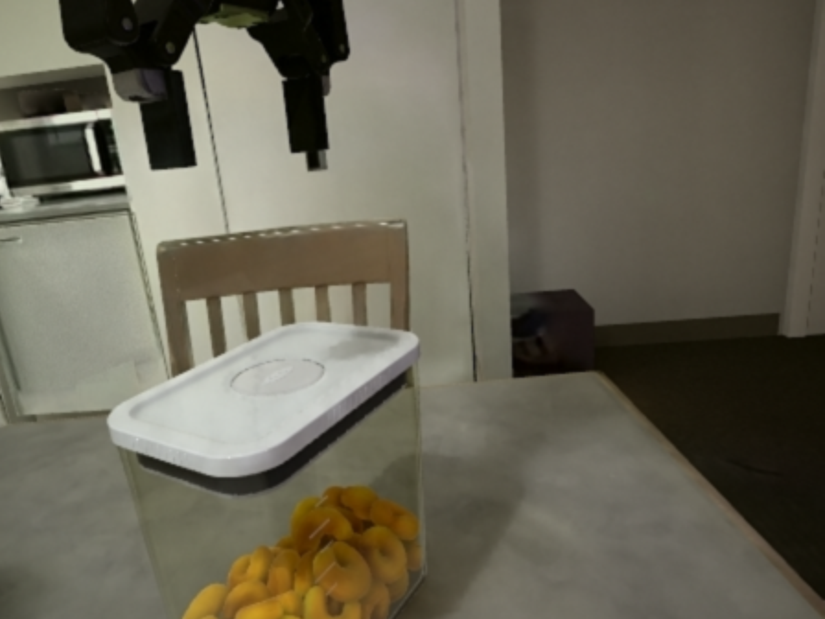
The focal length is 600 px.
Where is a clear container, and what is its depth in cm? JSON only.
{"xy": [334, 575], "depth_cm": 29.3}
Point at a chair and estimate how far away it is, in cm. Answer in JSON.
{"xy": [278, 251], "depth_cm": 100.5}
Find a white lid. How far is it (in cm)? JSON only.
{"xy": [244, 432], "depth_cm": 26.1}
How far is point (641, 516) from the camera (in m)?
0.423
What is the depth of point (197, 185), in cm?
202.0
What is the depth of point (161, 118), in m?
0.241
